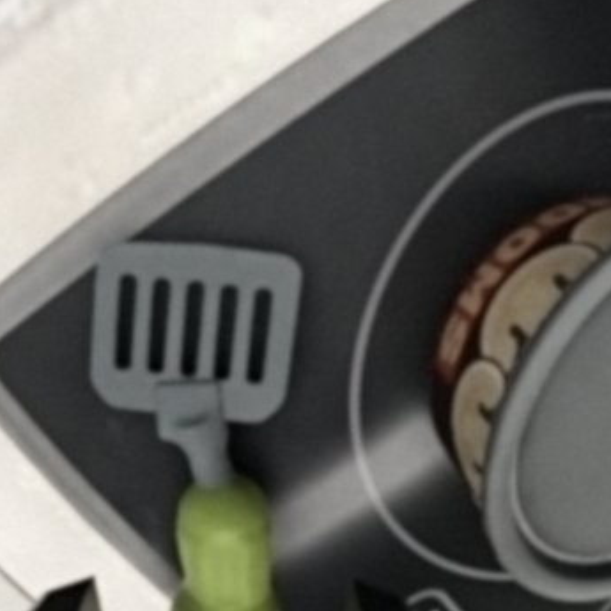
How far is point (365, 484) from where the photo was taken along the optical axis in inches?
4.34

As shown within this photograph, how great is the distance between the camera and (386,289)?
99 millimetres

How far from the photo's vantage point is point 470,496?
0.114m

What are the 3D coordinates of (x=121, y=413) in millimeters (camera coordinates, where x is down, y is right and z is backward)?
(20, -33, -100)

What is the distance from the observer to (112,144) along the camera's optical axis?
8.8cm

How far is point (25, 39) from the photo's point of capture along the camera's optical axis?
0.081m

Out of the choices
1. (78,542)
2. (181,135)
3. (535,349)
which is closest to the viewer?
(535,349)

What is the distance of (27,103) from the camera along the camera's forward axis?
0.084 metres

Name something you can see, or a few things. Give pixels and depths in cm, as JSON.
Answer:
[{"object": "spatula", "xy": [224, 588], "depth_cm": 9.4}]

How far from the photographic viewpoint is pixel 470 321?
0.297 feet

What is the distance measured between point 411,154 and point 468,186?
0.012 meters

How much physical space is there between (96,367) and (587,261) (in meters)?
0.078

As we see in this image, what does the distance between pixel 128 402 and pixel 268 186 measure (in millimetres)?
44

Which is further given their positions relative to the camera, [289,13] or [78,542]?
[78,542]

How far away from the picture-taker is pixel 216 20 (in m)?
0.084

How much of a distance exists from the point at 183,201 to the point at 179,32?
28mm

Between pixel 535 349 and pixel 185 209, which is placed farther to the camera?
pixel 185 209

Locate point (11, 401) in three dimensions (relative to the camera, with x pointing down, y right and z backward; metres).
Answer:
(0.019, -0.055, -0.098)
